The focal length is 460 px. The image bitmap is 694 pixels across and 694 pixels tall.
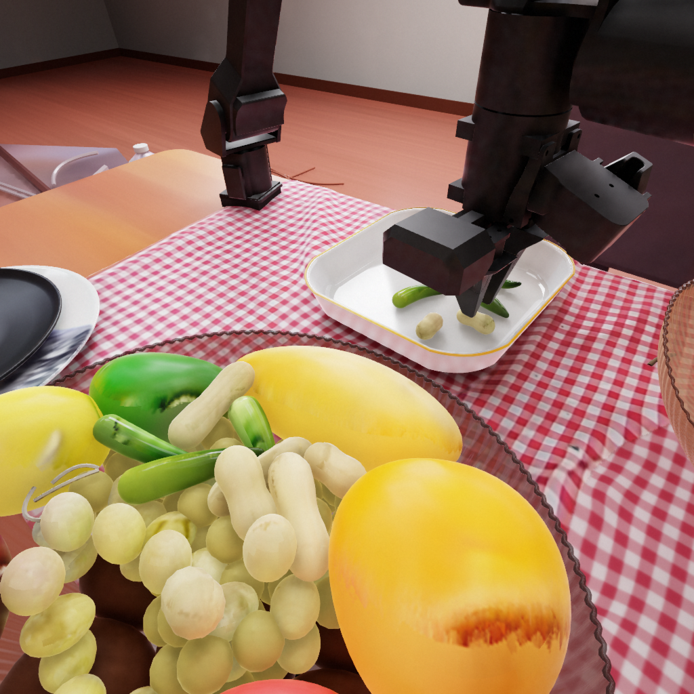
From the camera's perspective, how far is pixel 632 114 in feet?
0.71

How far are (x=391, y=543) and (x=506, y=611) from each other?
1.23 inches

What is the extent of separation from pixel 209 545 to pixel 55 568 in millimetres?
46

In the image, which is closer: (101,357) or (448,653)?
(448,653)

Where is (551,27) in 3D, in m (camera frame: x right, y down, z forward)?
(0.102, -0.160, 0.229)

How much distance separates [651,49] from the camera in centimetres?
19.7

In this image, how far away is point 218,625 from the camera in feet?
0.46

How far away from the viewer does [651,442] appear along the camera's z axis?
310 mm

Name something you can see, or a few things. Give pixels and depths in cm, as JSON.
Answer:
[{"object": "pepper", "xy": [261, 434], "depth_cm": 19.1}, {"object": "peanut", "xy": [191, 428], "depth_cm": 18.9}, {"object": "yellow-orange fruit", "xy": [428, 605], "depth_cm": 11.1}]

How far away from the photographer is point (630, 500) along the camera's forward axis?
11.05 inches

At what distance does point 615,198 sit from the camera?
267 mm

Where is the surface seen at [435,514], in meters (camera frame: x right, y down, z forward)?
(0.024, 0.046, 0.125)

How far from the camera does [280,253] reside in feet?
1.71

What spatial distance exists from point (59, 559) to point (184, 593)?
0.148ft

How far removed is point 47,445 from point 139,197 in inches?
23.11

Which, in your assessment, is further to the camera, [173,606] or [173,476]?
[173,476]

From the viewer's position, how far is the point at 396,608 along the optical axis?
113 mm

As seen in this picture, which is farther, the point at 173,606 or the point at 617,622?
the point at 617,622
